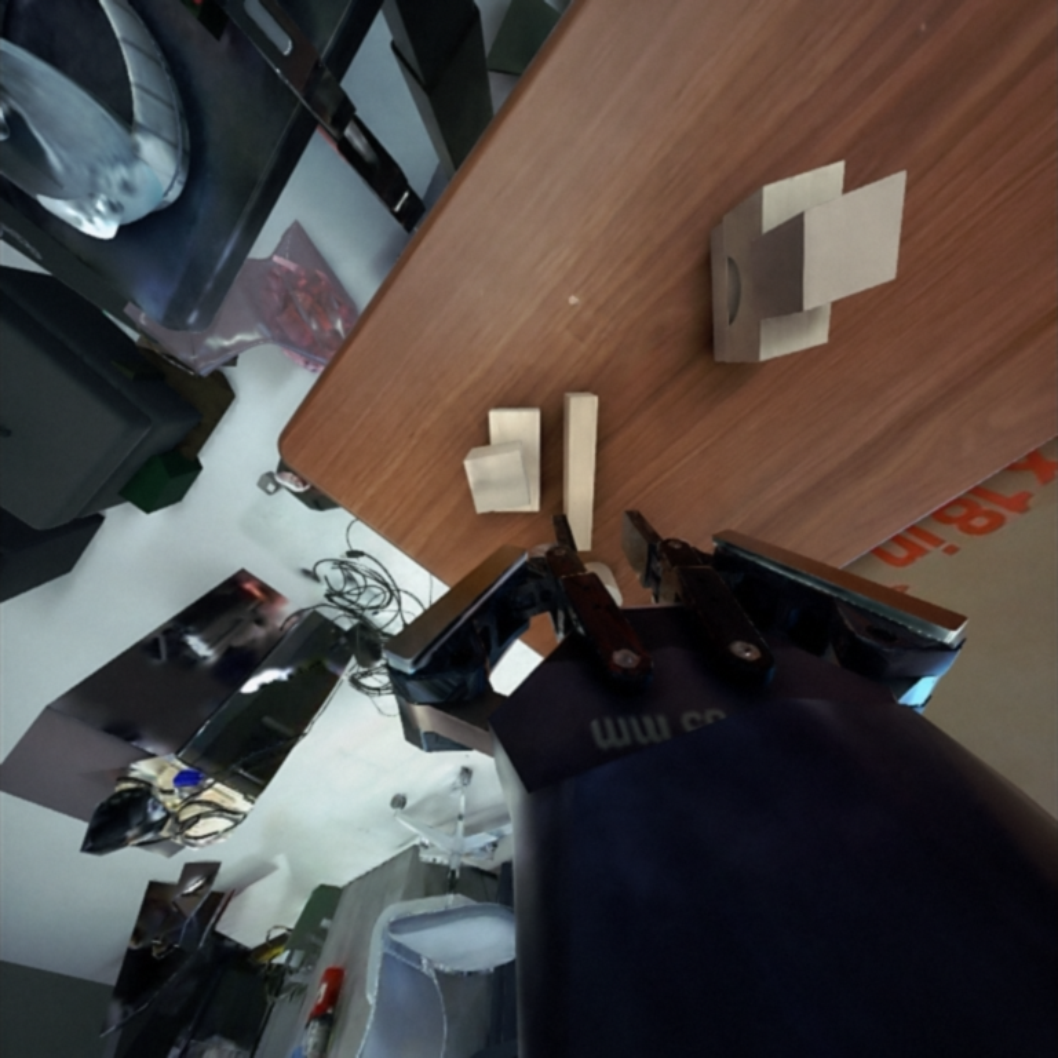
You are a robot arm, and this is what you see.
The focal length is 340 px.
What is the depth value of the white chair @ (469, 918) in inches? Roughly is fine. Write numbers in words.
fifty-three inches
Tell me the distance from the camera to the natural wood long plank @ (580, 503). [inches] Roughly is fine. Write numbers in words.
eight inches
